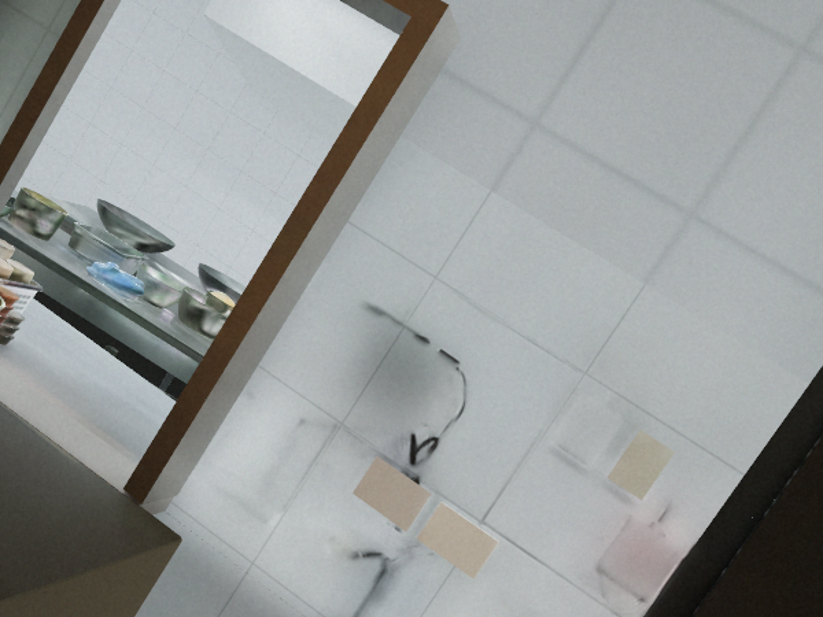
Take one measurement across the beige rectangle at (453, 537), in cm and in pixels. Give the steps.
Real size ≈ 12.0 cm
Opposite edges: (428, 519), (486, 560)
Apparent size = √((486 - 428)² + (560 - 519)²) = 71 px
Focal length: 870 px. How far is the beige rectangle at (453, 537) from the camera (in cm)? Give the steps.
Distance = focal length × real size / apparent size = 870 × 12.0 / 71 = 147.0 cm
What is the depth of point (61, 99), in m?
1.655
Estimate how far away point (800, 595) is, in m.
1.340
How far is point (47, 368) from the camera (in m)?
1.939
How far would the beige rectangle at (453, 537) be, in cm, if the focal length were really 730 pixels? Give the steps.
Distance = focal length × real size / apparent size = 730 × 12.0 / 71 = 123.4 cm
